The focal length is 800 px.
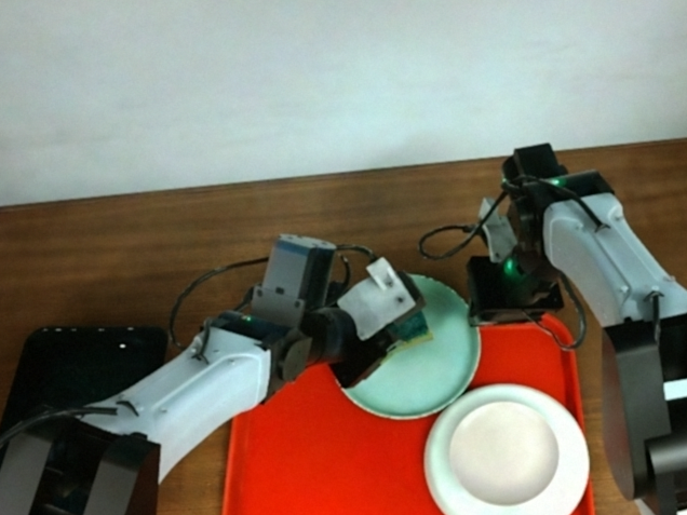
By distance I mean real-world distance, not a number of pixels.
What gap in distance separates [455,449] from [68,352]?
0.511 meters

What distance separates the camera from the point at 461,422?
900 millimetres

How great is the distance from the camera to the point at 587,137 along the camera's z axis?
112.5 centimetres

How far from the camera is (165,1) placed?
36.36 inches

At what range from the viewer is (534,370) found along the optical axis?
3.127 ft

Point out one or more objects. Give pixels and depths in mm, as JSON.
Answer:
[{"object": "white plate", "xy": [520, 492], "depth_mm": 842}]

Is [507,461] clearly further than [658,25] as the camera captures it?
No

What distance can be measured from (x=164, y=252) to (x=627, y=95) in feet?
2.185

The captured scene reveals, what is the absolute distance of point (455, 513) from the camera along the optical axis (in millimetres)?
850

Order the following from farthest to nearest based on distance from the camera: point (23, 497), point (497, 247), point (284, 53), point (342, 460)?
1. point (284, 53)
2. point (342, 460)
3. point (497, 247)
4. point (23, 497)

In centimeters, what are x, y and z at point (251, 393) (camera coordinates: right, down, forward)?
(-7.5, 11.2, 65.5)

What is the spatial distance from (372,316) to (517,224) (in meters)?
0.186

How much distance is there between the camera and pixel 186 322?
1.058 metres

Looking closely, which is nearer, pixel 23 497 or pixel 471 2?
pixel 23 497

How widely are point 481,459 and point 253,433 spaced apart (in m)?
0.274

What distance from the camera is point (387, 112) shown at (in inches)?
42.33

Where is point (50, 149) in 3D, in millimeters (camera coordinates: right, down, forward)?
(-396, -146, 1117)

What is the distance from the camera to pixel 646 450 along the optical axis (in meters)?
0.517
